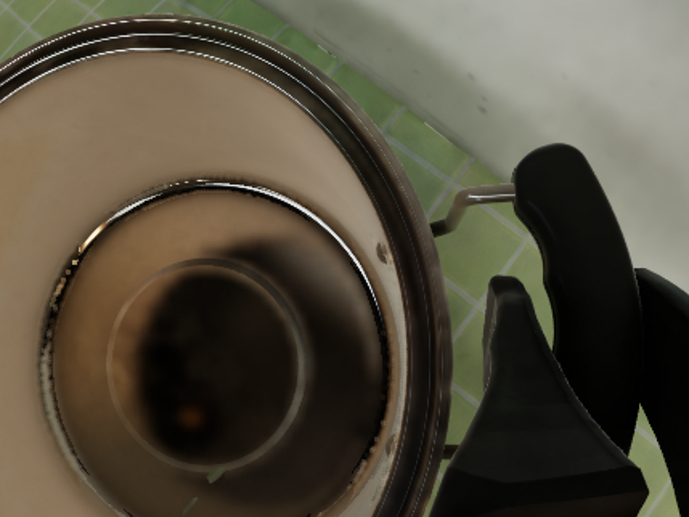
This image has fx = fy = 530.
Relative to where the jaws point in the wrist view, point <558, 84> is 3.5 centimetres up.
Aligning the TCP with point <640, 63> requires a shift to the right.
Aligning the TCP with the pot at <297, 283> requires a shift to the left.
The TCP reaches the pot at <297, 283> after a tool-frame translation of 8.6 centimetres left, 7.3 centimetres down and 12.3 centimetres forward.
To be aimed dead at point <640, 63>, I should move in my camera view up.
